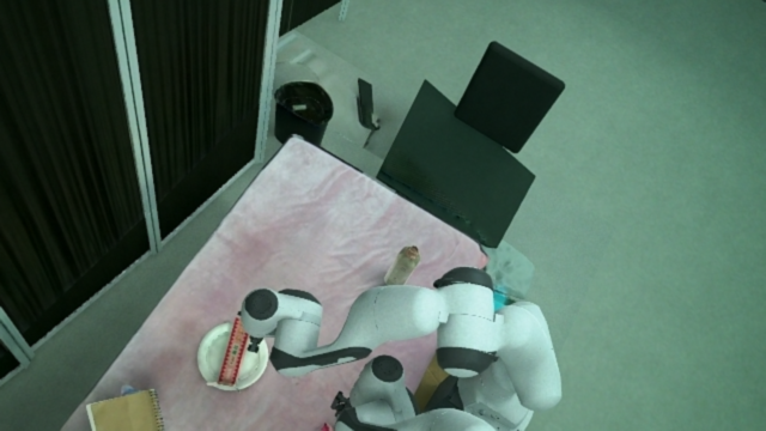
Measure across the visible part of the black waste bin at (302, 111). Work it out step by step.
Physical span ~ 24.4 cm
Edges: (275, 113), (333, 113)
Span in pixels = 333 - 275 = 58 px
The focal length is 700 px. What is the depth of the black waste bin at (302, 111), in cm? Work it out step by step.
Distance from the camera = focal length * physical span / span in pixels = 700 * 24.4 / 58 = 294.5 cm
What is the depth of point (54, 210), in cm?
189.6
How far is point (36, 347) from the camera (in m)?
2.370
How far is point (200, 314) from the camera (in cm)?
184.8
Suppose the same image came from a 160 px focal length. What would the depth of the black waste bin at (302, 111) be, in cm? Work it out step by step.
Distance from the camera = focal length * physical span / span in pixels = 160 * 24.4 / 58 = 67.3 cm
